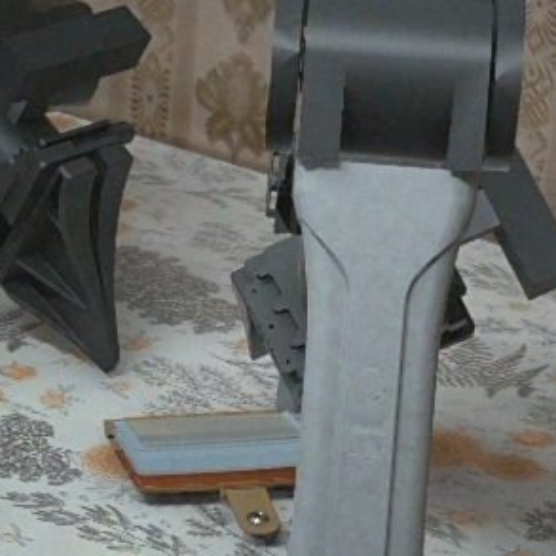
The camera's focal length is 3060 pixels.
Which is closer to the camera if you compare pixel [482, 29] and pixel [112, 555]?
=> Pixel [482, 29] is nearer the lens.
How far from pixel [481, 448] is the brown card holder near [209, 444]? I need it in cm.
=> 16 cm or so.
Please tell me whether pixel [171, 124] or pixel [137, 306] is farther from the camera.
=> I think pixel [171, 124].
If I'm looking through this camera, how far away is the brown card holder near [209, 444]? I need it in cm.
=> Around 159 cm.
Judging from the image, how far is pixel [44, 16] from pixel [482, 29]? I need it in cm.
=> Around 68 cm.
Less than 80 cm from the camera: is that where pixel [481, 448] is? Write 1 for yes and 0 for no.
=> 0
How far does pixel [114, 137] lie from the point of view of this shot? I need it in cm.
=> Depth: 167 cm.
